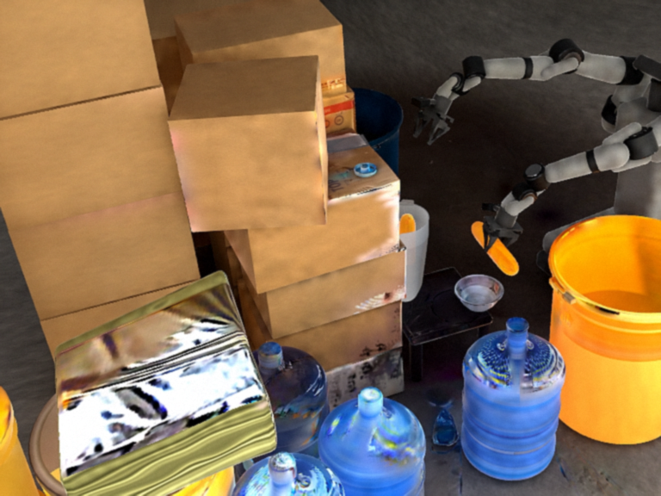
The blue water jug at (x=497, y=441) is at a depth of 2.31 m.
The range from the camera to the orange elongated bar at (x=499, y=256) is 2.49 m.
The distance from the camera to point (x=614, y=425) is 2.41 m.
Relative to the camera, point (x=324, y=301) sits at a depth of 2.38 m.
